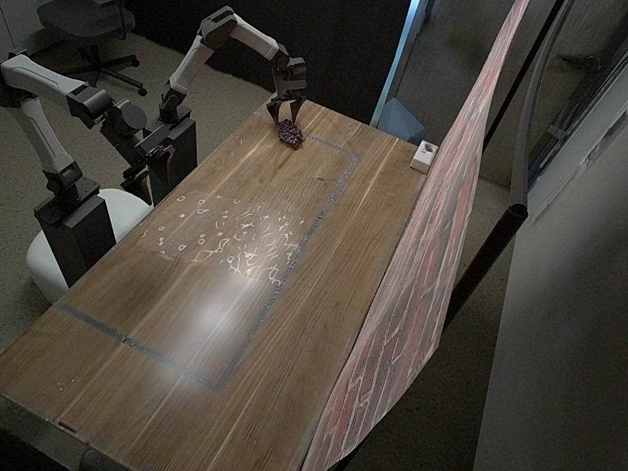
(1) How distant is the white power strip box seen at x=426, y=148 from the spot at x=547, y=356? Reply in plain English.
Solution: The real-world distance between the spot at x=547, y=356 and the white power strip box seen at x=426, y=148 is approximately 0.93 m.
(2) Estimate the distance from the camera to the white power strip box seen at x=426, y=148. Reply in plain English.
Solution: The z-distance from the camera to the white power strip box seen at x=426, y=148 is 1.77 m.
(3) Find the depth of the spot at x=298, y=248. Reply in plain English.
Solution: The z-distance from the camera to the spot at x=298, y=248 is 1.40 m.
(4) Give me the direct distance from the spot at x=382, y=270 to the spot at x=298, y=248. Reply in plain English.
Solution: A straight line from the spot at x=382, y=270 to the spot at x=298, y=248 would be 0.27 m long.
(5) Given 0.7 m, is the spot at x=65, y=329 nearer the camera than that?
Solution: no
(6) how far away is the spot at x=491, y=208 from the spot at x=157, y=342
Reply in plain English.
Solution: Going straight from the spot at x=157, y=342 to the spot at x=491, y=208 covers 2.48 m.
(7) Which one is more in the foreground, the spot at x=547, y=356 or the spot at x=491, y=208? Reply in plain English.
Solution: For the spot at x=547, y=356 versus the spot at x=491, y=208, closer to the camera is the spot at x=547, y=356.
